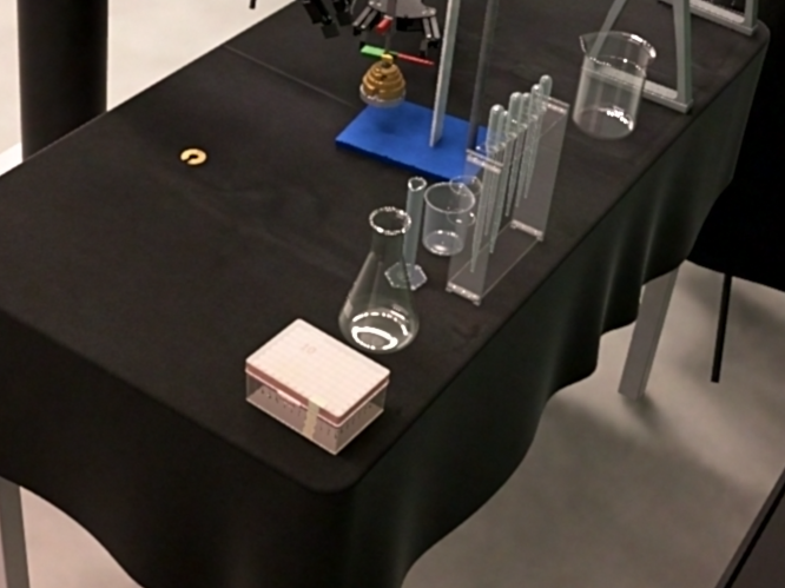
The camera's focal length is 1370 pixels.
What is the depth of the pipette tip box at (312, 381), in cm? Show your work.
True span ≈ 12.9 cm
Endpoints: (259, 348), (373, 419)
Span in the image = √((373 - 259)² + (419 - 348)²) = 134 px
Depth = focal length · true span / span in the image = 1370 · 12.9 / 134 = 131.9 cm
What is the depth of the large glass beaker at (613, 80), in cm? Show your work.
True span ≈ 14.1 cm
Endpoints: (606, 140), (619, 31)
Span in the image = √((619 - 606)² + (140 - 31)²) = 110 px
Depth = focal length · true span / span in the image = 1370 · 14.1 / 110 = 175.6 cm
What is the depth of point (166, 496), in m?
1.391
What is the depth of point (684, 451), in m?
2.376
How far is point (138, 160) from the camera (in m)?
1.646
